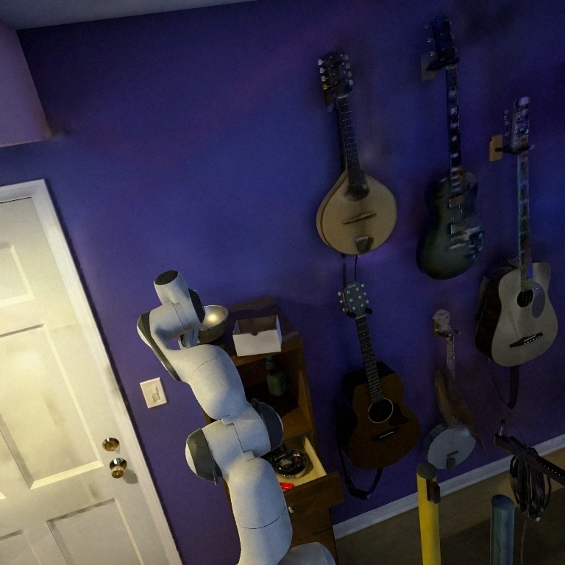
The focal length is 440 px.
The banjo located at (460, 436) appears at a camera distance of 2.3 m.
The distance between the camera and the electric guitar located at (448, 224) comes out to 1.8 m.
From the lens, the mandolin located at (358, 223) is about 1.7 m away.
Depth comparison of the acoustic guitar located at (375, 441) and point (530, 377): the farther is point (530, 377).
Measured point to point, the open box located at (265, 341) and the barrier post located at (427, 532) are 0.9 m apart.
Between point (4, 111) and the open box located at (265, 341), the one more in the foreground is point (4, 111).
